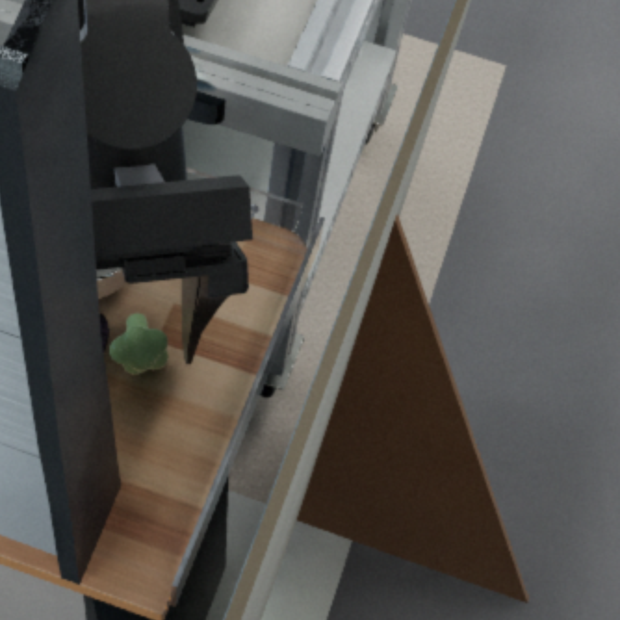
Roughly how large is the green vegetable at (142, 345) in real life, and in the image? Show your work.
True size ≈ 2.9 cm
Edges: (123, 367), (157, 329)
Size in pixels = √((157 − 123)² + (367 − 329)²) = 51 px
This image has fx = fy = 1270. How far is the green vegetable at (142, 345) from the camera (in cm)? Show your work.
Depth = focal length × true size / size in pixels = 1270 × 2.9 / 51 = 72.2 cm
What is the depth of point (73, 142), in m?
0.443
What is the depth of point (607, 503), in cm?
129.4
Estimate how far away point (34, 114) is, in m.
0.379
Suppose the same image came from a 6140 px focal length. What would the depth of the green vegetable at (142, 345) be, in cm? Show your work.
Depth = focal length × true size / size in pixels = 6140 × 2.9 / 51 = 349.1 cm
